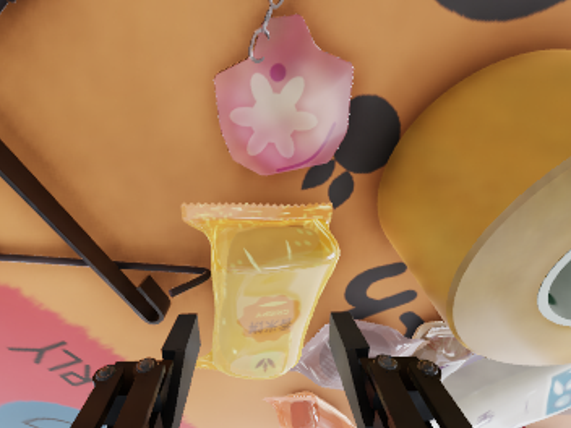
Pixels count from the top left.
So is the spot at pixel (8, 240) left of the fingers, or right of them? left
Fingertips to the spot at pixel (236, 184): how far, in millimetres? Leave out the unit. 57
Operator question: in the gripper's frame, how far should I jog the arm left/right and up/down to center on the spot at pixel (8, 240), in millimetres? 103 to the left; 31 up
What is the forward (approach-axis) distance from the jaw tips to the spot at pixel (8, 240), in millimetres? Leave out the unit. 17
